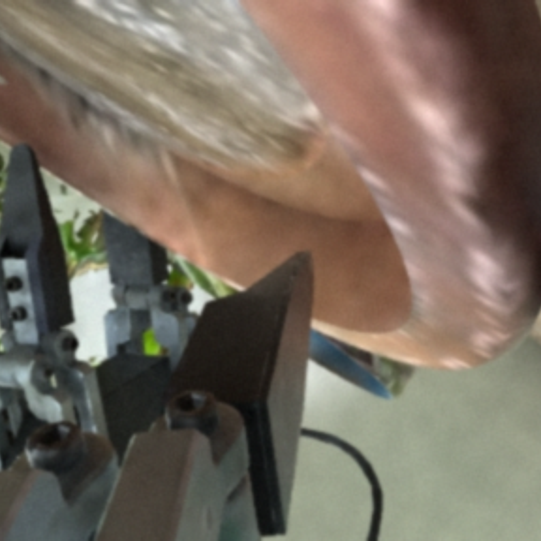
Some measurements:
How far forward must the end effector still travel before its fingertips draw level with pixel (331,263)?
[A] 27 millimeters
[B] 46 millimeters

[B] 46 millimeters

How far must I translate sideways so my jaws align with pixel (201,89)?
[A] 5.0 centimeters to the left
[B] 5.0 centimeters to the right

[A] 5.0 centimeters to the left

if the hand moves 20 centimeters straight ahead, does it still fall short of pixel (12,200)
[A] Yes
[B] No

[B] No

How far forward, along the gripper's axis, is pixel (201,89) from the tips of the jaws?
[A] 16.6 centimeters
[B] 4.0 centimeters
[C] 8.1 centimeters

[B] 4.0 centimeters

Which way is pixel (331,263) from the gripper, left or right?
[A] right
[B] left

[B] left

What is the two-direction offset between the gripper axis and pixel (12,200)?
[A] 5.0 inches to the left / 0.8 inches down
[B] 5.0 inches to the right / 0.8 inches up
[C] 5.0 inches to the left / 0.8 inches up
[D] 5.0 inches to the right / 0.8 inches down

[A] 5.0 inches to the left / 0.8 inches down

